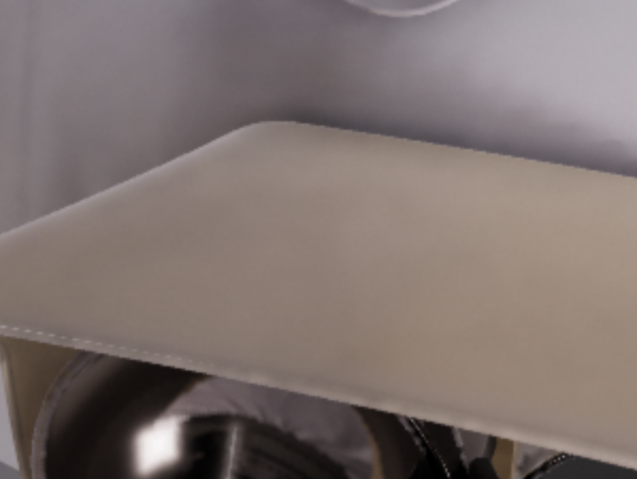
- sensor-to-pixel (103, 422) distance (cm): 20.8
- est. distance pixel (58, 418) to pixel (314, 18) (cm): 14.3
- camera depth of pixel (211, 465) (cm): 23.0
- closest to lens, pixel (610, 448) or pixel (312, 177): pixel (610, 448)
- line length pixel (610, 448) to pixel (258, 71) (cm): 18.8
